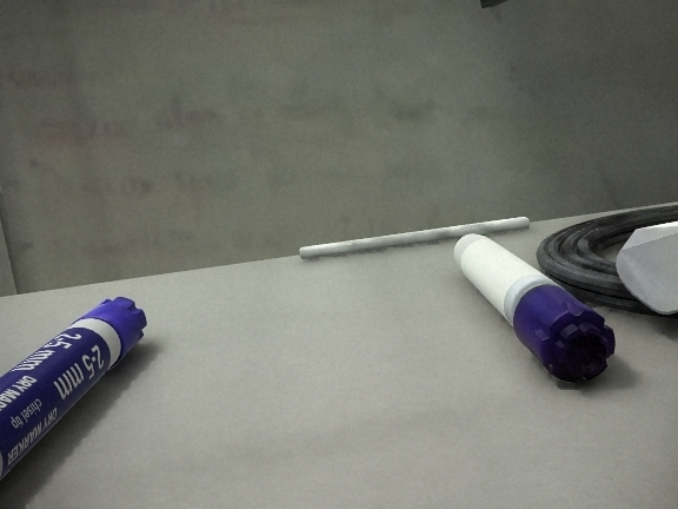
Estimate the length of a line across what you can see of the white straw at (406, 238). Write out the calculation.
Physical size ≈ 12.5 cm
Edge pixels: (300, 253), (529, 222)
Size in the image = √((529 - 300)² + (253 - 222)²) = 231 px
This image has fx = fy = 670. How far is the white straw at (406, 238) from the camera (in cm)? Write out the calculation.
Distance = focal length × physical size / size in the image = 670 × 12.5 / 231 = 36.3 cm
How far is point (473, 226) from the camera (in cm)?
36.1
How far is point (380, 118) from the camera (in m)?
0.92
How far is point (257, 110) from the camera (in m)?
0.89
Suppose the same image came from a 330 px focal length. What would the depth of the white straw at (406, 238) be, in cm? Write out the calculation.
Distance = focal length × physical size / size in the image = 330 × 12.5 / 231 = 17.9 cm
